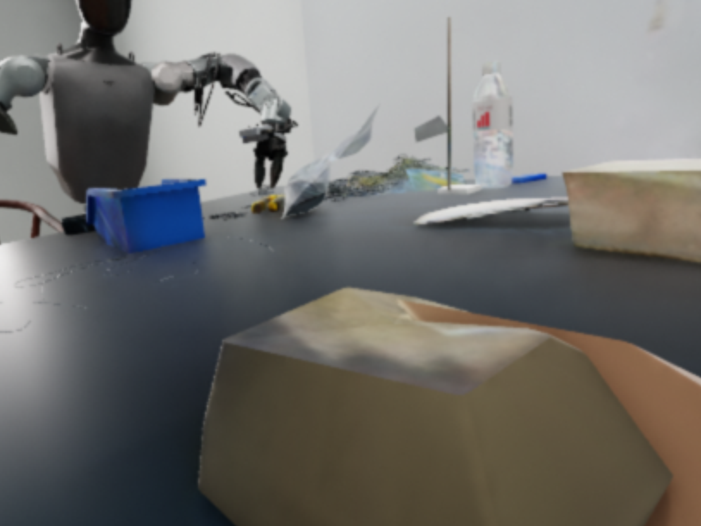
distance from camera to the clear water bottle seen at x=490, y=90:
84.7 centimetres
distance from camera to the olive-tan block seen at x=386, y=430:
11.6 centimetres
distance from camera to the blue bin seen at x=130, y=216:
53.9 centimetres
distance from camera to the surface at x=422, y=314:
16.4 centimetres
